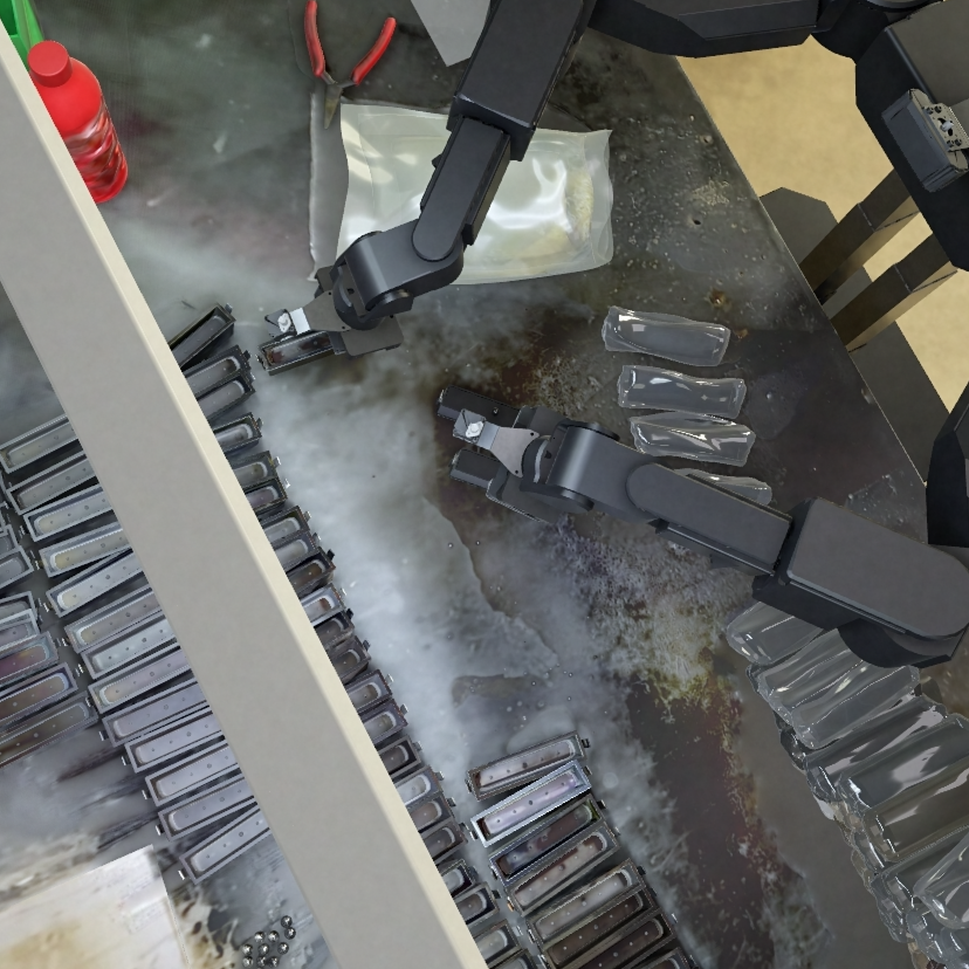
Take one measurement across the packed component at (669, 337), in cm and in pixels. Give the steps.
Physical size ≈ 14.5 cm
Edge pixels: (602, 326), (726, 347)
Size in pixels = √((726 - 602)² + (347 - 326)²) = 126 px
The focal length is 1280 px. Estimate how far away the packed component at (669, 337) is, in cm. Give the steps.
Distance from the camera = focal length · physical size / size in pixels = 1280 · 14.5 / 126 = 147.3 cm
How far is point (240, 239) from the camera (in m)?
1.506
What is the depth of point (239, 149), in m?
1.534
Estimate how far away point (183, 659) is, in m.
1.359
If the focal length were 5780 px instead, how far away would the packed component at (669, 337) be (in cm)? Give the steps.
Distance from the camera = focal length · physical size / size in pixels = 5780 · 14.5 / 126 = 665.2 cm
